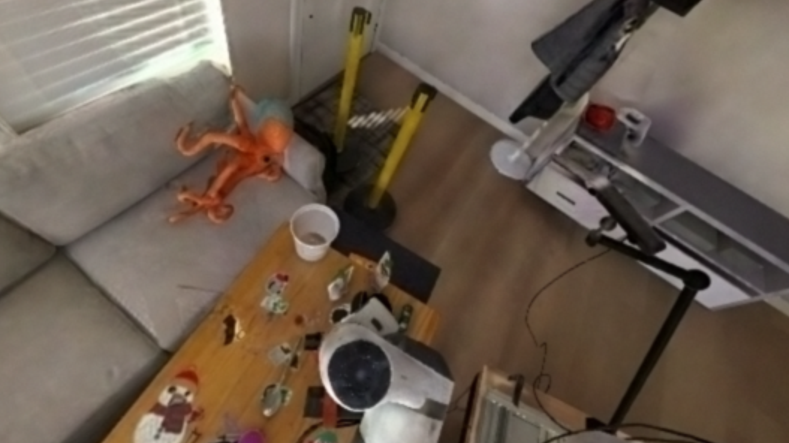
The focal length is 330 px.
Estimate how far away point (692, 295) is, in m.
0.753
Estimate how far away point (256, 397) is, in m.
0.714
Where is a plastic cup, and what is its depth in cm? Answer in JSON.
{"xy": [309, 232], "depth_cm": 94.1}
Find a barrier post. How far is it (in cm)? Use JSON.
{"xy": [361, 196], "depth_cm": 209.4}
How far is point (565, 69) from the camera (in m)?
1.881
